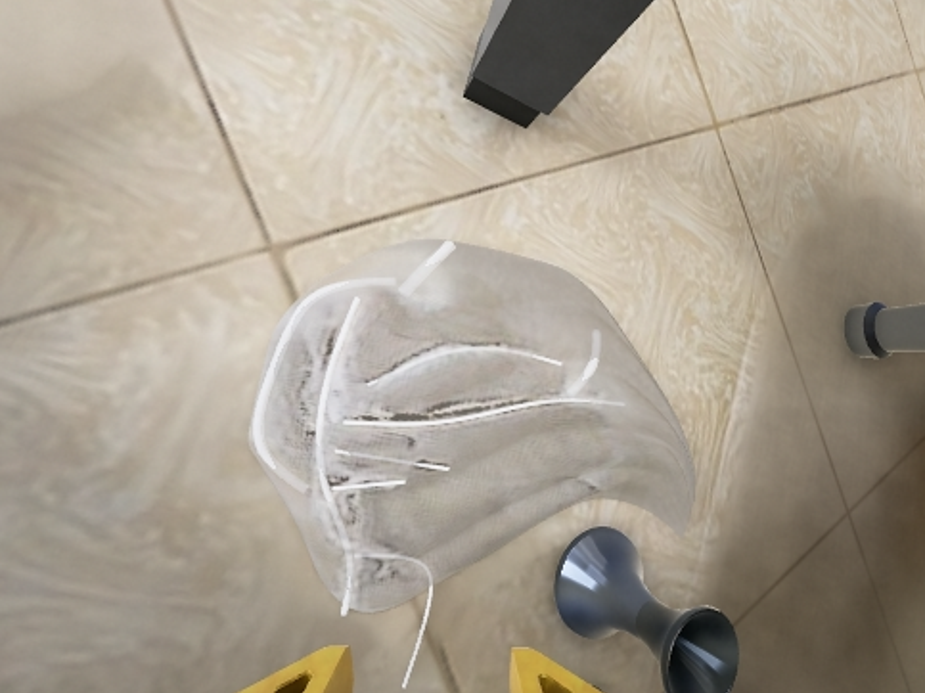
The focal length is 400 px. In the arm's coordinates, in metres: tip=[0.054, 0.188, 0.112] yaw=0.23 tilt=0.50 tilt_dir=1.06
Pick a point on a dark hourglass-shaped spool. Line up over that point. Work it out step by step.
Dark hourglass-shaped spool: pixel (598, 561)
Spot straight below the gripper: (379, 525)
Gap right in the image ≈ 0.106 m
Gap up in the image ≈ -0.032 m
Image right, in the arm's axes = (cos(yaw), sin(yaw)) = (cos(0.23), sin(0.23)) = (0.974, 0.228)
Image up, in the arm's axes = (-sin(yaw), cos(yaw)) = (-0.228, 0.974)
Move = gap right × image right + gap up × image up = 0.106 × (0.974, 0.228) + (-0.032) × (-0.228, 0.974) = (0.111, -0.007) m
New position = tip + move = (0.054, 0.188) + (0.111, -0.007) = (0.165, 0.181) m
Length of the move = √(0.111² + (-0.007)²) = 0.111 m
Already lined up (within 0.02 m)? 0.111 ≥ 0.02, so no
